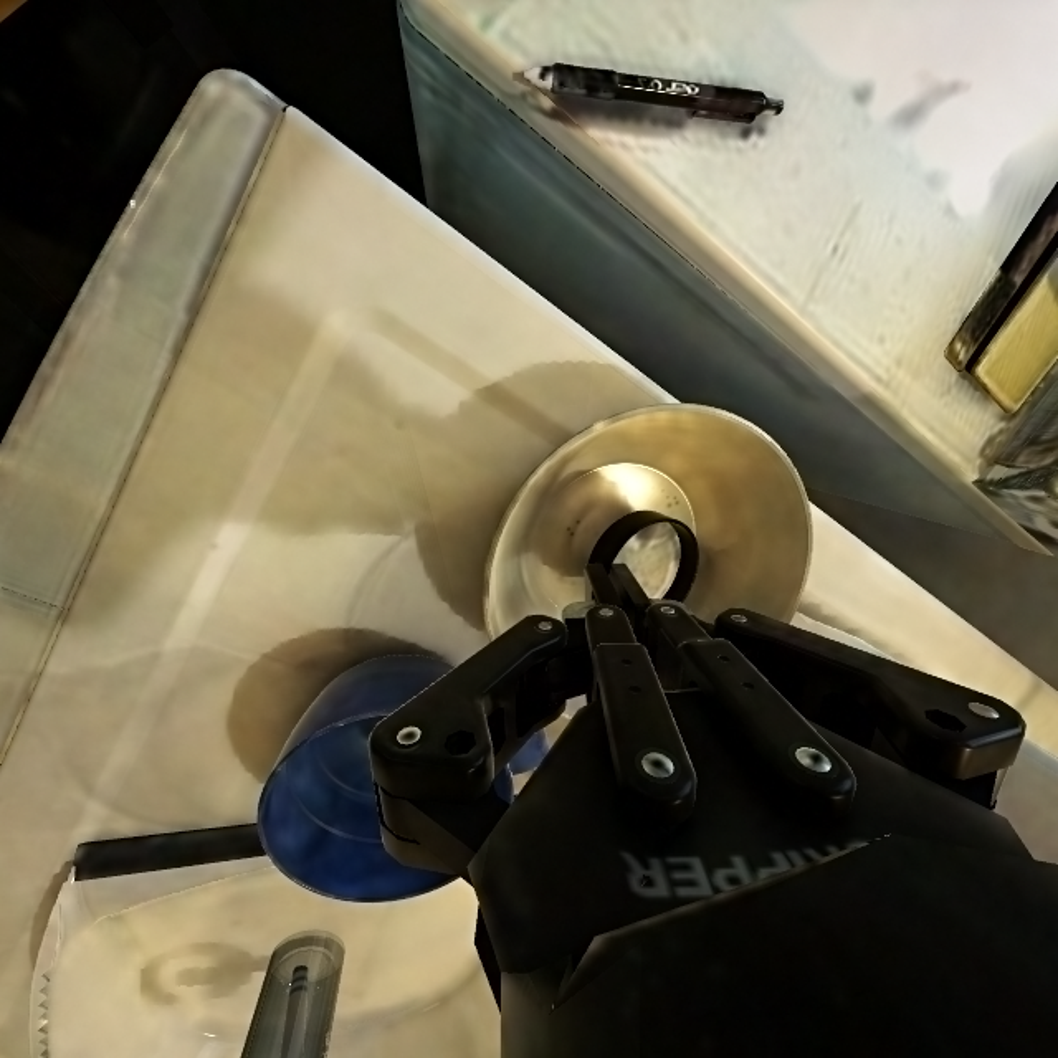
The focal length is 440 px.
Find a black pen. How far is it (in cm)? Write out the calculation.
Location: (710, 101)
Endpoints: (524, 75), (781, 111)
Apparent span = sqrt((781 - 524)^2 + (111 - 75)^2) = 260 px
Real span ≈ 14.3 cm
Depth = focal length * real span / apparent span = 440 * 14.3 / 260 = 24.2 cm
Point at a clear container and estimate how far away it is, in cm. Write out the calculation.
Location: (280, 1020)
Endpoints: (261, 990), (336, 1003)
Apparent span = sqrt((336 - 261)^2 + (1003 - 990)^2) = 76 px
Real span ≈ 4.1 cm
Depth = focal length * real span / apparent span = 440 * 4.1 / 76 = 23.7 cm
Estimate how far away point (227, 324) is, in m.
0.16
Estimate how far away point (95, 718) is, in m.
0.20
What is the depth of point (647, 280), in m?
0.34
